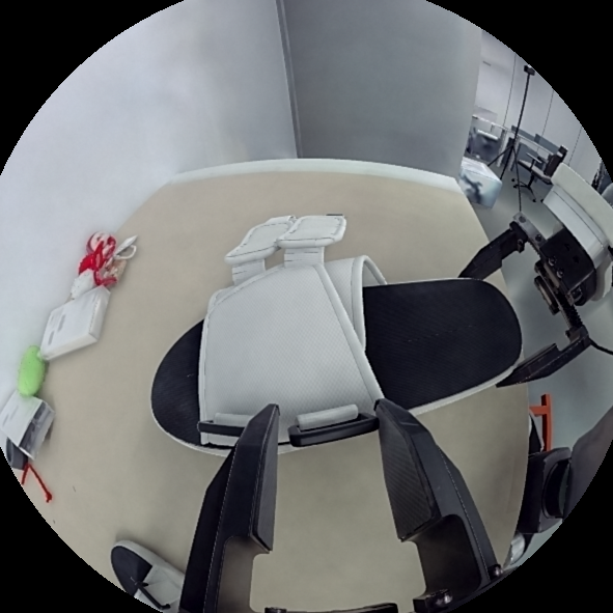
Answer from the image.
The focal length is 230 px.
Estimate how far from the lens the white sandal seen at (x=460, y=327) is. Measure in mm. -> 122 millimeters
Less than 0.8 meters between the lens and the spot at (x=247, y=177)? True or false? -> True
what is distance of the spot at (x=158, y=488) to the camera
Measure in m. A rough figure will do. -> 0.14 meters
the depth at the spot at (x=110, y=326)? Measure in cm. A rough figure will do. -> 25 centimeters
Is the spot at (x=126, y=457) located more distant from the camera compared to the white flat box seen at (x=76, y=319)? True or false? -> False
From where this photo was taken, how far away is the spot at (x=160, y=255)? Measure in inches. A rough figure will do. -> 12 inches
